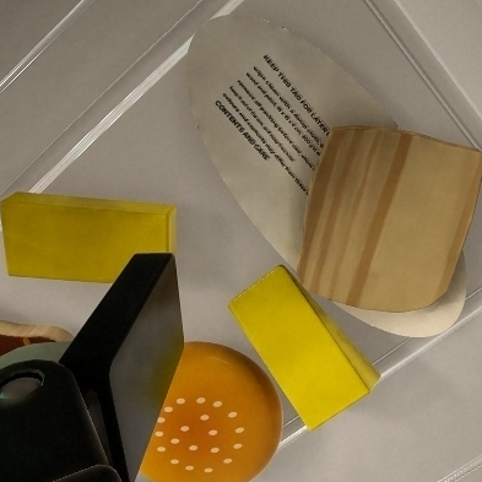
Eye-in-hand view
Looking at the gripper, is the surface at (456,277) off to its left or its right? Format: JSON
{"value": "right"}
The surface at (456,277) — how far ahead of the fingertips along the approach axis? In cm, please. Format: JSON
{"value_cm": 9.9}
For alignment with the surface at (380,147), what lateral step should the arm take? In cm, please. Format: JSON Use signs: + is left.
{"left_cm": -1.2}
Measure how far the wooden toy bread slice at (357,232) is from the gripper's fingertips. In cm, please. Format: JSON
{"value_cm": 9.5}
